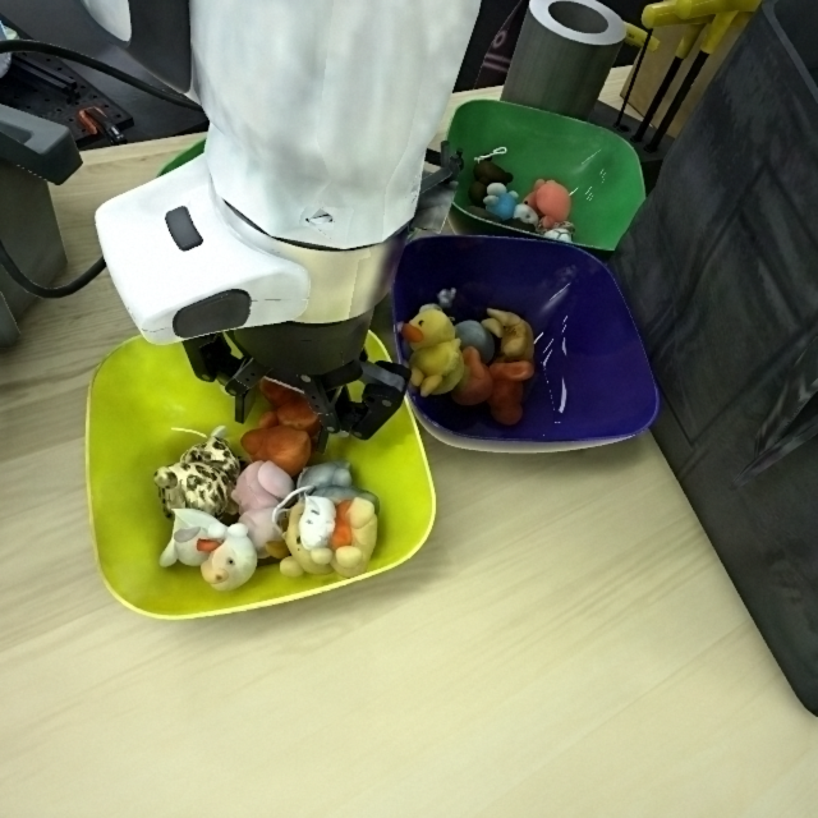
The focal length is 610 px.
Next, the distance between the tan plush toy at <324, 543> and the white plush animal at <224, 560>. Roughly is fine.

0.06 m

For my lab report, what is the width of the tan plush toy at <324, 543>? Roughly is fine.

0.06 m

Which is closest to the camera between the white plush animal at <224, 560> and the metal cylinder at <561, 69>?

The white plush animal

